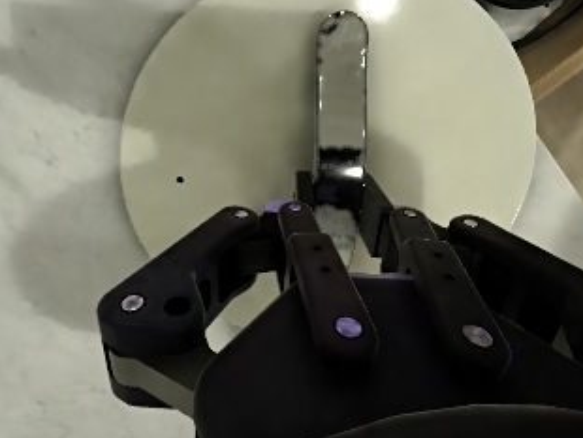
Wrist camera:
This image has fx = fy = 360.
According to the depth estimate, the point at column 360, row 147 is 14.9 centimetres from the camera.
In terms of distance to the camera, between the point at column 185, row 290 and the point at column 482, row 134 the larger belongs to the point at column 482, row 134.
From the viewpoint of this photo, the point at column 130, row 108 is 15.9 centimetres away.
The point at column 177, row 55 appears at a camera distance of 14.9 centimetres.
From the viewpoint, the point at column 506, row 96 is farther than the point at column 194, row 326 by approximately 8.9 centimetres.
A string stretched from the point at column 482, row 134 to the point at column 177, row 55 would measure 14.9 centimetres.
